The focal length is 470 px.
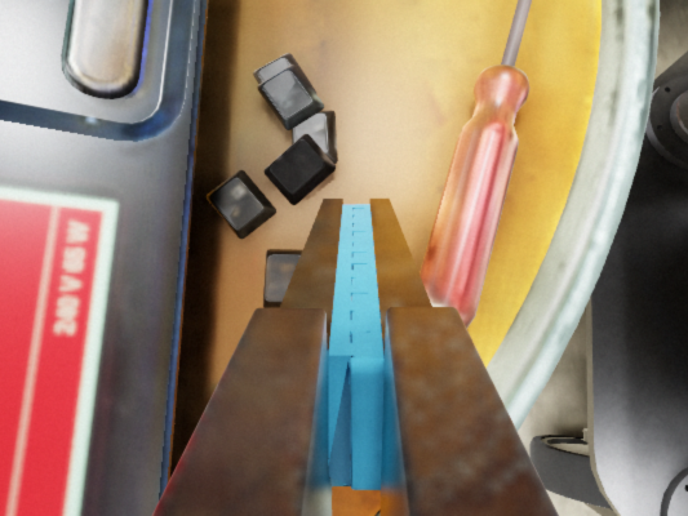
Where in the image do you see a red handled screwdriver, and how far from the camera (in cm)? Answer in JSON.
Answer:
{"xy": [462, 194], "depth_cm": 9.7}

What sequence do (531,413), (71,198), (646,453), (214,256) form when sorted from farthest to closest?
(531,413), (646,453), (214,256), (71,198)

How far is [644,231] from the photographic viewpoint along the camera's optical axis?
40.5cm

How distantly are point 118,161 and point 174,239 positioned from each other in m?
0.016

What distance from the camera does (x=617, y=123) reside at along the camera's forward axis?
10.5 cm

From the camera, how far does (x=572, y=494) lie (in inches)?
18.65

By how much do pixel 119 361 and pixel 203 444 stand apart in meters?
0.058

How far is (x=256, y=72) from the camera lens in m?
0.112

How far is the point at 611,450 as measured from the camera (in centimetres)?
37.2

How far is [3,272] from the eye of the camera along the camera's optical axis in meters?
0.071

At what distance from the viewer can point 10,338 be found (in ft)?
0.230

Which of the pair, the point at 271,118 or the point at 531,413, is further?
the point at 531,413

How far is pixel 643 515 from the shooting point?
362mm

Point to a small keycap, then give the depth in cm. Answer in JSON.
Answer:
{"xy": [247, 200], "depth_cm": 10.7}

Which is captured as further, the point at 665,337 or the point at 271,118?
the point at 665,337

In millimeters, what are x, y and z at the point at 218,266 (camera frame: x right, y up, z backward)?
(-28, -2, -107)

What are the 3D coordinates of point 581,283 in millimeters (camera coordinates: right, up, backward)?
(51, -5, -99)

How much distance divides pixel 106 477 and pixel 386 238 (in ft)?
0.184

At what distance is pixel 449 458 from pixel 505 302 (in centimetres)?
8.6
